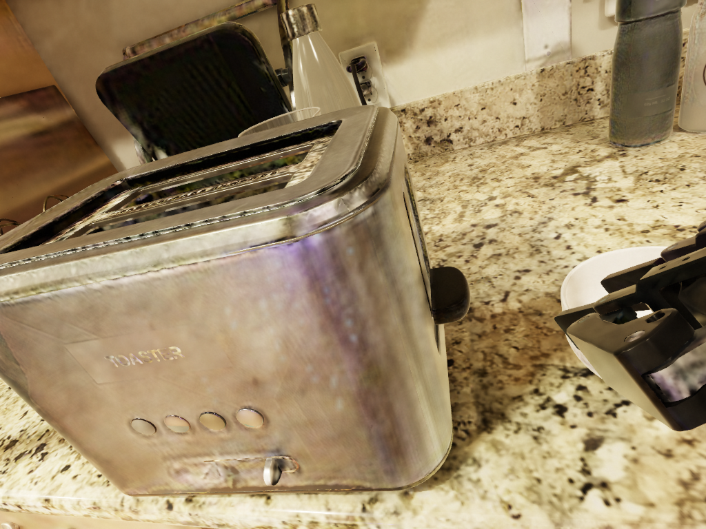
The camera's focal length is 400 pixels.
Input: From where the camera stands, is the silver toaster @ (225, 270) or the grey water bottle @ (642, 102) closer?
Output: The silver toaster, it seems.
Input: Please estimate how far pixel (247, 412) lies from the grey water bottle @ (642, 102). [centimetres] Round it.
Output: I get 58 cm.
Input: Where along the depth axis is pixel (556, 38), counting from the camera? [centimetres] Round it.
Output: Looks like 62 cm.
Input: Give me the depth of pixel (247, 412). [centimetres] Round it.
Output: About 21 cm from the camera.
Input: Distance of pixel (621, 434) relative to pixel (556, 38)? [centimetres] Round it.
Output: 62 cm
Input: Let me know the depth of pixel (621, 434). [centimetres] Round it.
Output: Approximately 24 cm.
